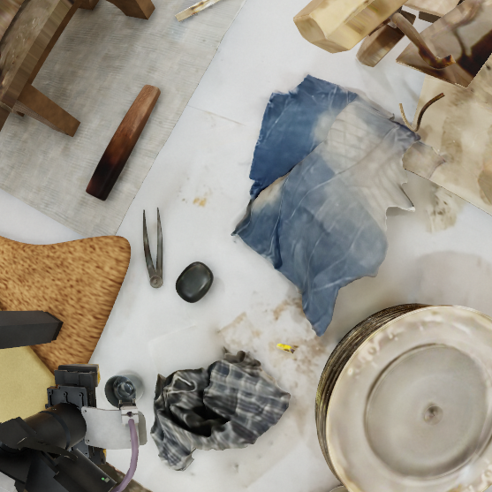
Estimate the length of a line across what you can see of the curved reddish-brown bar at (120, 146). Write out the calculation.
Real size ≈ 23.6 cm
Edge pixels: (94, 196), (153, 85)
Apparent size = √((153 - 94)² + (196 - 85)²) = 126 px
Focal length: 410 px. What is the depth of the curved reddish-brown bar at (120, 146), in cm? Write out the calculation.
Depth = focal length × real size / apparent size = 410 × 23.6 / 126 = 76.8 cm
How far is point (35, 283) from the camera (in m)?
0.703
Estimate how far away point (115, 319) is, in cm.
70.1
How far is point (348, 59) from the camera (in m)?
0.671
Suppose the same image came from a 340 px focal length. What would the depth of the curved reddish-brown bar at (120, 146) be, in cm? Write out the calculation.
Depth = focal length × real size / apparent size = 340 × 23.6 / 126 = 63.7 cm
